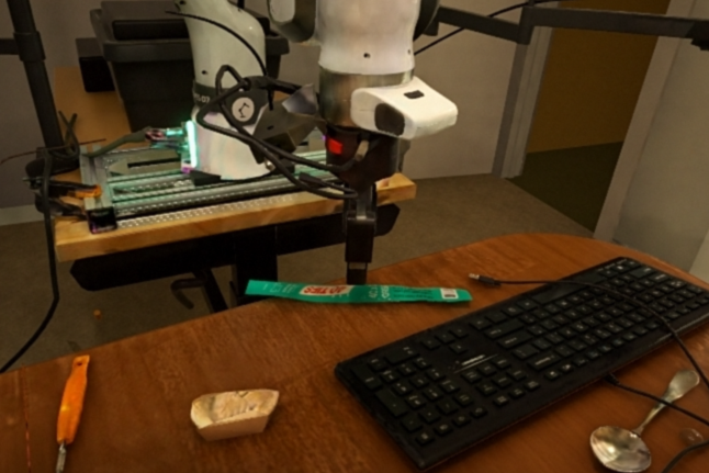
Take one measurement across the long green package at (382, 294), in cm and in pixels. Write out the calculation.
True size ≈ 26.1 cm
Endpoints: (247, 289), (471, 298)
Size in the image = sqrt((471 - 247)^2 + (298 - 289)^2) = 224 px
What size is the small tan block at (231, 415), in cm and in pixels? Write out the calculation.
True size ≈ 6.7 cm
Endpoints: (191, 419), (273, 411)
Size in the image = sqrt((273 - 191)^2 + (419 - 411)^2) = 82 px
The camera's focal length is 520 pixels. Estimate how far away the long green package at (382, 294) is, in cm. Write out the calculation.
Depth = focal length * true size / size in the image = 520 * 26.1 / 224 = 60.6 cm
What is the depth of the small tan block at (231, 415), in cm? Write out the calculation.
Depth = focal length * true size / size in the image = 520 * 6.7 / 82 = 42.5 cm
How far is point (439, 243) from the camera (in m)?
2.312
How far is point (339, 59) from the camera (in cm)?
45.1
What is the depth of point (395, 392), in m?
0.465
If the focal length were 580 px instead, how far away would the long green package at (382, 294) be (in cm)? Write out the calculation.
Depth = focal length * true size / size in the image = 580 * 26.1 / 224 = 67.6 cm
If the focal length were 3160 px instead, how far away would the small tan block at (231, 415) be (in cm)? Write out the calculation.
Depth = focal length * true size / size in the image = 3160 * 6.7 / 82 = 258.2 cm
